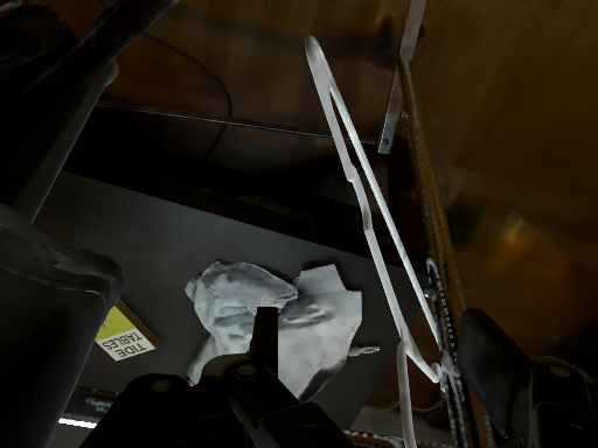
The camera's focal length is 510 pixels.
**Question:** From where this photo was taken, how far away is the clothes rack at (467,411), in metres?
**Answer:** 0.317 m.

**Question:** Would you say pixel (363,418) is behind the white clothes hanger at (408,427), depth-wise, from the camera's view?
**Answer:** Yes.

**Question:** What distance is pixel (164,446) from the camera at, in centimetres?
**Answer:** 10.7 cm.

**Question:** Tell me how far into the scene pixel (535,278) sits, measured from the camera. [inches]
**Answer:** 50.9 in.

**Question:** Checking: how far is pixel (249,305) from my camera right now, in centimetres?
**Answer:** 78.1 cm.

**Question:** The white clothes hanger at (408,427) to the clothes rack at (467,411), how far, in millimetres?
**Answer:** 52 mm.

